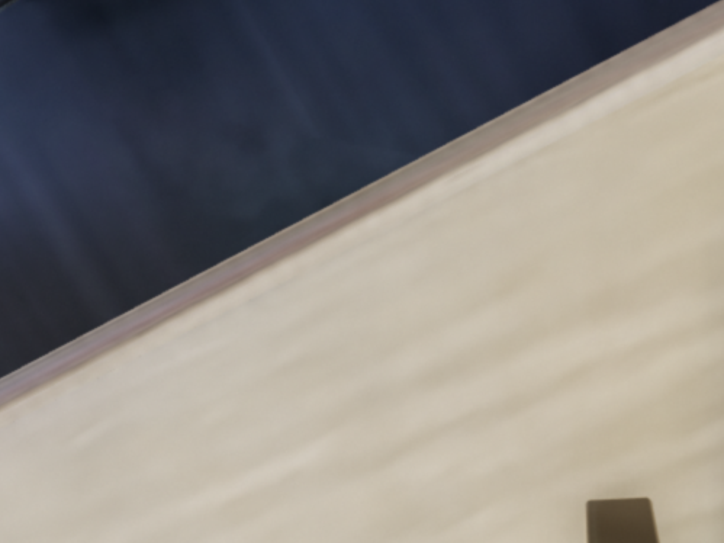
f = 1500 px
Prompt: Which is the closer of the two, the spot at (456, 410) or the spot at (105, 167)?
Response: The closer one is the spot at (456, 410).

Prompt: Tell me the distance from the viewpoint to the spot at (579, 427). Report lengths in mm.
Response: It's about 183 millimetres away.

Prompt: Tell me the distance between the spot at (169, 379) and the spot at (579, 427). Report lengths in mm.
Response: 52 millimetres or so.

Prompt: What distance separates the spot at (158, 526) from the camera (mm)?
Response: 195 millimetres or so.

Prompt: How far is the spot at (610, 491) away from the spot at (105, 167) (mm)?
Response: 850 millimetres

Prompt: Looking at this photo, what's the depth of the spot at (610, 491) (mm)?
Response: Roughly 185 millimetres from the viewpoint.

